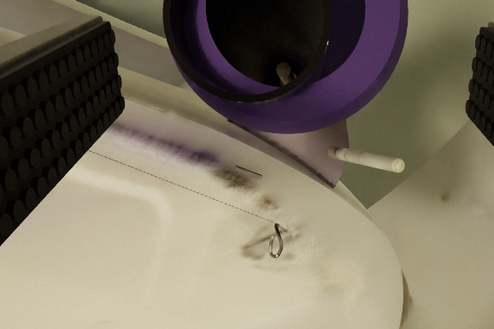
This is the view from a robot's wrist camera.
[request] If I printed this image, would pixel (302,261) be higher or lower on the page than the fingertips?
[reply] Pixel (302,261) is lower in the image.
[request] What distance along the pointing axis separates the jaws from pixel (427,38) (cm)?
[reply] 40 centimetres along the approach axis.
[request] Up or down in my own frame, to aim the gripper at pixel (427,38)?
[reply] Shift down.
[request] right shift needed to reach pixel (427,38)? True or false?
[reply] true
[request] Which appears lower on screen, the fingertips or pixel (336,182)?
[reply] Pixel (336,182) is lower in the photo.
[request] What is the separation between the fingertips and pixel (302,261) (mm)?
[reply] 117 millimetres from the fingertips.
